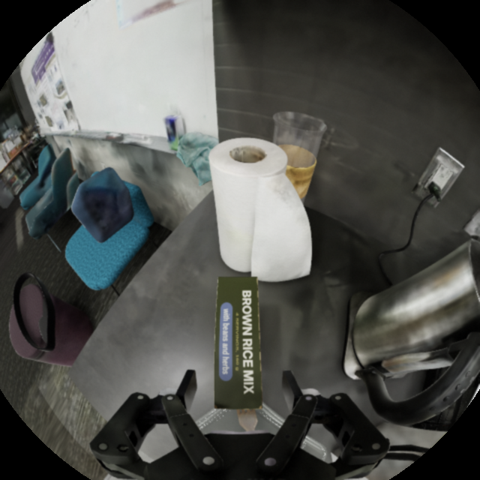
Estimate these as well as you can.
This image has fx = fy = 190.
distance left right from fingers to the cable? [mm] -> right 306
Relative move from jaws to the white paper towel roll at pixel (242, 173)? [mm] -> right 3; up 185; forward 24
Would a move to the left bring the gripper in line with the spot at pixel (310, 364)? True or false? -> False
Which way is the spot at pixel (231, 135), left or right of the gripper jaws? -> left
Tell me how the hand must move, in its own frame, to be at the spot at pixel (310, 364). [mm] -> right 113; down 70; forward 118
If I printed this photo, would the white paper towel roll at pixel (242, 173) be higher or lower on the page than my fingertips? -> Higher
